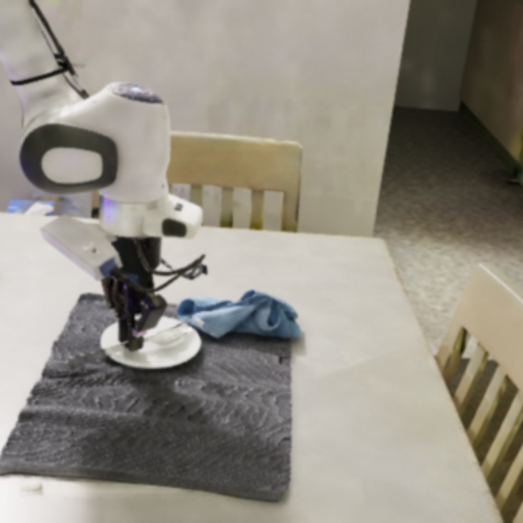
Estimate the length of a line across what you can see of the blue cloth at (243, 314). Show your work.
Actual span ≈ 18.3 cm
Endpoints: (176, 314), (298, 314)
Span in pixels = 298 − 176 = 122 px
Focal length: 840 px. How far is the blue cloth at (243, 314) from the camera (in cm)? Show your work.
Depth = focal length × actual span / span in pixels = 840 × 18.3 / 122 = 126.0 cm
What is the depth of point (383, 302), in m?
1.382
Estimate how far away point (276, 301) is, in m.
1.230
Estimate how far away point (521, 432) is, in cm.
238.2
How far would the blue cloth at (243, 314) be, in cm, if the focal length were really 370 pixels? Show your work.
Depth = focal length × actual span / span in pixels = 370 × 18.3 / 122 = 55.5 cm
